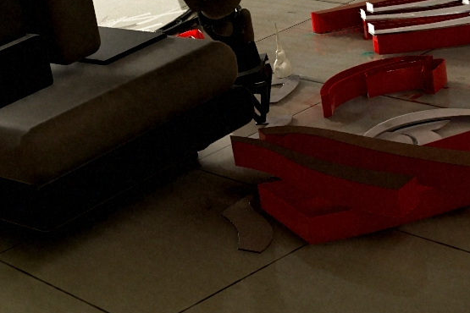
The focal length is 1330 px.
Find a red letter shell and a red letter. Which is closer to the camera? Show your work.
Red letter shell: pixel (415, 75), depth ~ 236.9 cm
Red letter: pixel (252, 153), depth ~ 206.3 cm
Comparison: 206.3 < 236.9
Closer to the camera: red letter
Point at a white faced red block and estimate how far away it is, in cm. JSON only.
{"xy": [435, 35], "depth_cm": 255.3}
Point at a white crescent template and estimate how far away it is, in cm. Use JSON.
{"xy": [451, 113], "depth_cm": 221.1}
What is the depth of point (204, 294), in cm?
180.8
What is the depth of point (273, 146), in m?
2.031
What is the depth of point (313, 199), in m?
2.021
